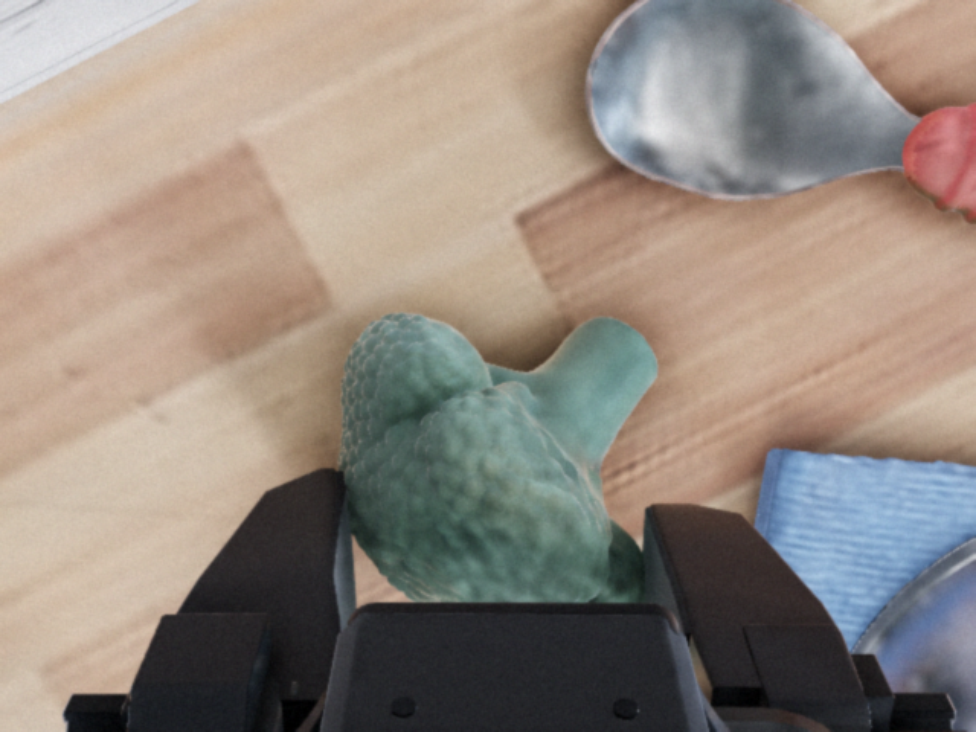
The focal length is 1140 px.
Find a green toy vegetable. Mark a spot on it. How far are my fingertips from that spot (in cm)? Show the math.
Where the fingertips would meet: pixel (497, 546), depth ≈ 16.7 cm
Green toy vegetable: pixel (420, 407), depth ≈ 15.1 cm
Ahead = object depth - fingertip depth = 15.1 - 16.7 = -1.6 cm
Right of the fingertips ≈ -1.0 cm
Down from the fingertips ≈ -2.1 cm
Total distance = √(ahead² + right² + down²) = √((-1.6)² + (-1.0)² + (-2.1)²) = 2.8 cm
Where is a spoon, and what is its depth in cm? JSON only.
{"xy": [795, 96], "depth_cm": 17.6}
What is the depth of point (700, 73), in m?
0.173
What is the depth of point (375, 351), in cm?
15.5
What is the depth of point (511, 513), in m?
0.142
